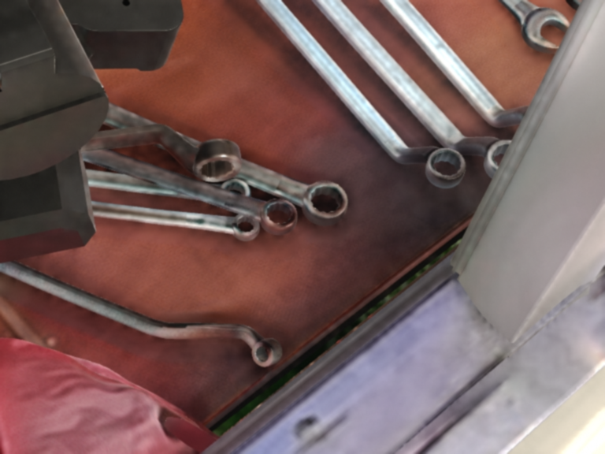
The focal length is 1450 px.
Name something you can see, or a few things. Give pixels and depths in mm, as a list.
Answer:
- dark combination wrench (164, 176): 727 mm
- large combination wrench (304, 193): 734 mm
- long offset ring wrench (404, 83): 773 mm
- dark offset ring wrench (212, 161): 734 mm
- bent offset wrench (127, 315): 687 mm

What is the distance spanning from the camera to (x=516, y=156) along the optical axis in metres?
0.561

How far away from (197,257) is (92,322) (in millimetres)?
62

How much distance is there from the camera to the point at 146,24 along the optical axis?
0.599 metres

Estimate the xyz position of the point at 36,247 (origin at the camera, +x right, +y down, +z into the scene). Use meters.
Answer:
(-0.110, 0.008, 0.600)

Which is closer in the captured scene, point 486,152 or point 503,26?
point 486,152

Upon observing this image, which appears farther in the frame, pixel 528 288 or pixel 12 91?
pixel 528 288

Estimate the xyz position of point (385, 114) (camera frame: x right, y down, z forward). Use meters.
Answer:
(0.044, -0.060, 0.775)

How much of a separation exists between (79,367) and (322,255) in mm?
161

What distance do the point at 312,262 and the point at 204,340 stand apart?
0.070m

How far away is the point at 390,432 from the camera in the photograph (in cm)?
60.6

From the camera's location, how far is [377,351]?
623 mm

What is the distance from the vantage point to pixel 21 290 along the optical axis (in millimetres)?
696

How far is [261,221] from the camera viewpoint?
72.0cm

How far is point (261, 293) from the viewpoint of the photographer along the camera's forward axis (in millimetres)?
713

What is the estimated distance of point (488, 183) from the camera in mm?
762

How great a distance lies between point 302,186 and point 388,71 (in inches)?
3.36
